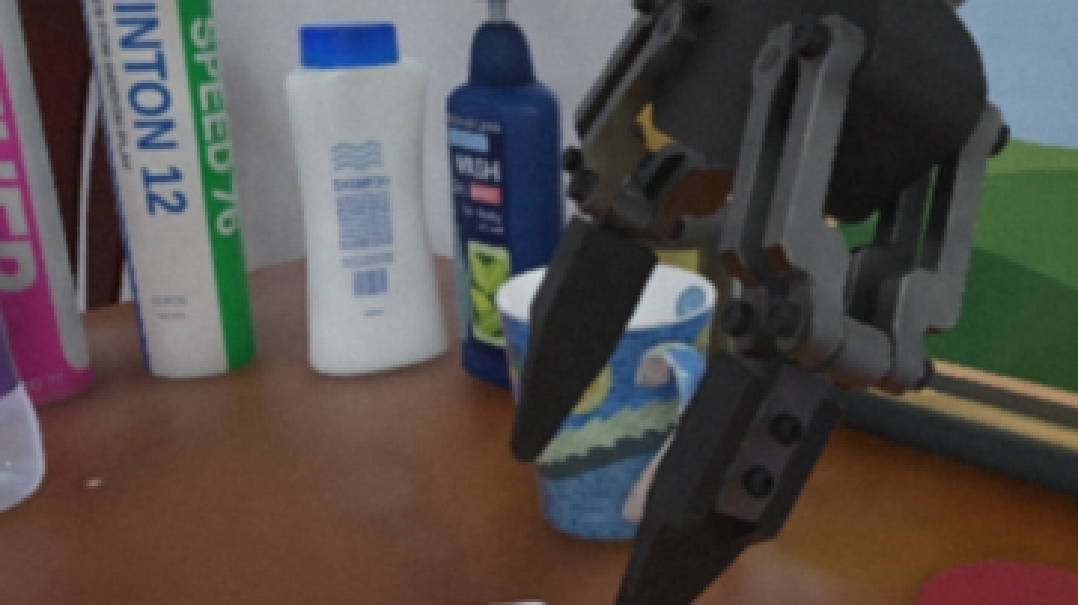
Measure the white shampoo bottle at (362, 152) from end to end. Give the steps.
Real span ≈ 20.1 cm
Opposite edges: (352, 21), (379, 368)
Span in pixels = sqrt((379 - 352)^2 + (368 - 21)^2) = 348 px
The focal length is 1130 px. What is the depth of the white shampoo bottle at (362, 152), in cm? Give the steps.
Depth = focal length * real span / span in pixels = 1130 * 20.1 / 348 = 65.3 cm
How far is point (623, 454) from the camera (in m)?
0.47
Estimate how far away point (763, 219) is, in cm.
18.5
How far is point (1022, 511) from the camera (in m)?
0.52
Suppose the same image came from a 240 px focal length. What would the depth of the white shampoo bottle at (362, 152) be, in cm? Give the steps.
Depth = focal length * real span / span in pixels = 240 * 20.1 / 348 = 13.9 cm
